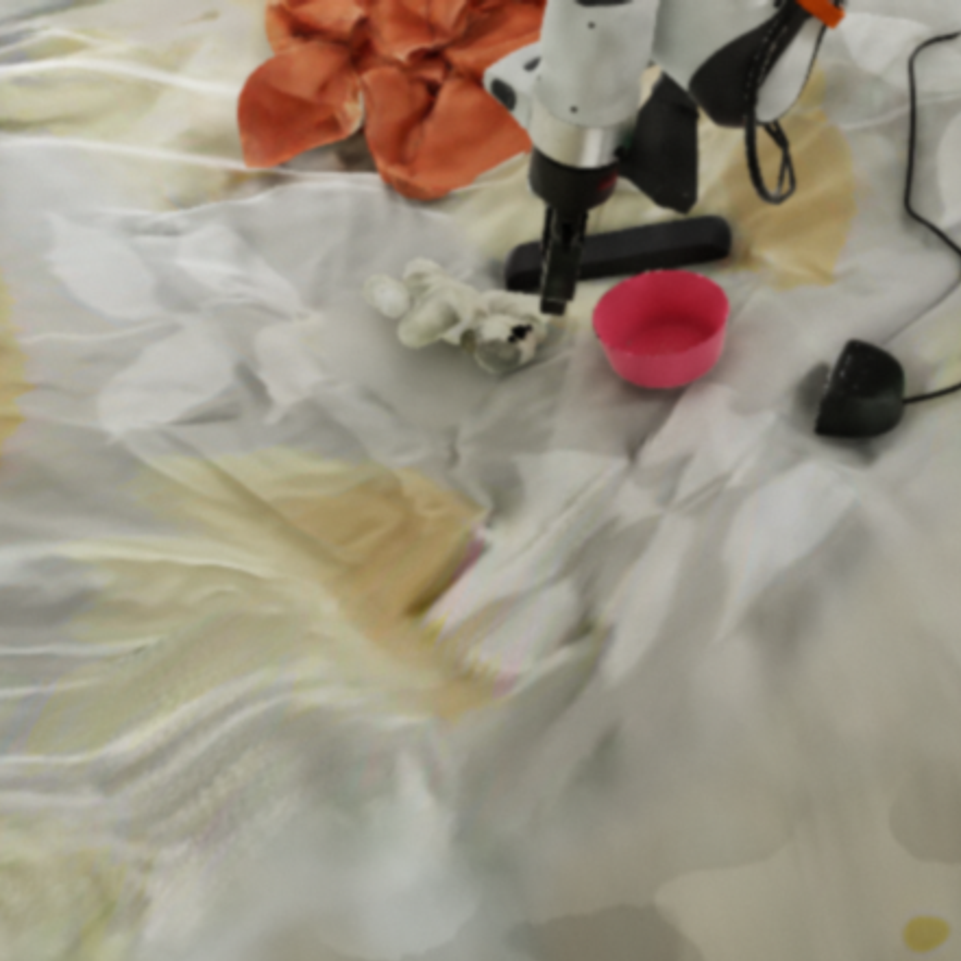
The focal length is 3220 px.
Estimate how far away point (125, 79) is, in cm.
322.4
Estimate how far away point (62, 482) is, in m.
2.83
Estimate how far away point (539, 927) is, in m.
2.46
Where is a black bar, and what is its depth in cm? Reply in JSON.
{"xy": [643, 258], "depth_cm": 293.0}
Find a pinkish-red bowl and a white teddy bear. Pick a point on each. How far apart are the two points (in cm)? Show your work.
Pinkish-red bowl: pixel (683, 314), depth ≈ 283.9 cm
White teddy bear: pixel (445, 299), depth ≈ 283.5 cm
Difference across the image ≈ 21.0 cm
Depth difference = 283.9 - 283.5 = 0.4 cm
Distance = sqrt(difference across the image^2 + depth difference^2) = sqrt(21.0^2 + 0.4^2) = 21.0 cm
